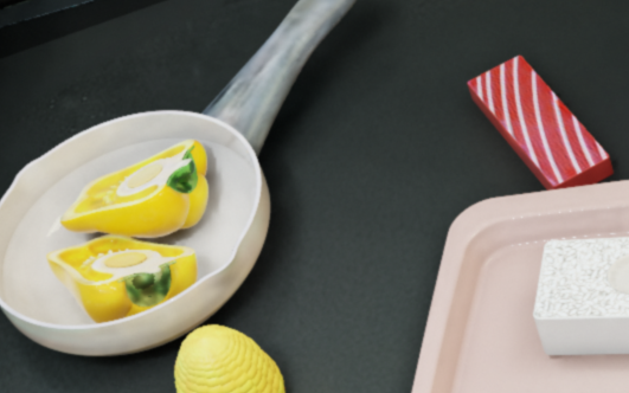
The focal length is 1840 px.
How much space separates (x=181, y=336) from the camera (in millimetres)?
706

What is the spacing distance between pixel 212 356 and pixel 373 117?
159 millimetres

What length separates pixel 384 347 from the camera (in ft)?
2.207

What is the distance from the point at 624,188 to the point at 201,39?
237 millimetres

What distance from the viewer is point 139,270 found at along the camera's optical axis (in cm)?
69.0

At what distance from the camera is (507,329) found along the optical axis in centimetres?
65.8

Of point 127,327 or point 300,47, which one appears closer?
point 127,327

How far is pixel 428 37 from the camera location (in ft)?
2.585

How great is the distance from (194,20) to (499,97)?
0.174 meters

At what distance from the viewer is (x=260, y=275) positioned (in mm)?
717

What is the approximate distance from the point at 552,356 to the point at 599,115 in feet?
0.404

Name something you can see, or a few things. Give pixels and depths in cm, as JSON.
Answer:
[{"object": "yellow ridged toy food", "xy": [211, 378], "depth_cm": 64.5}]

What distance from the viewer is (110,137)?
765 millimetres

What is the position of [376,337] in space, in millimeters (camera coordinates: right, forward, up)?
(23, 677, -52)

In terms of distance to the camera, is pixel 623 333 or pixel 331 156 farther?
pixel 331 156

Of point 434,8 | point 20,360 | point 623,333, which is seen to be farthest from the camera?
point 434,8

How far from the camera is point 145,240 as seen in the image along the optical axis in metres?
0.746

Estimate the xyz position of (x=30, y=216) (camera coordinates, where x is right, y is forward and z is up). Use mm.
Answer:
(-117, 759, -8)
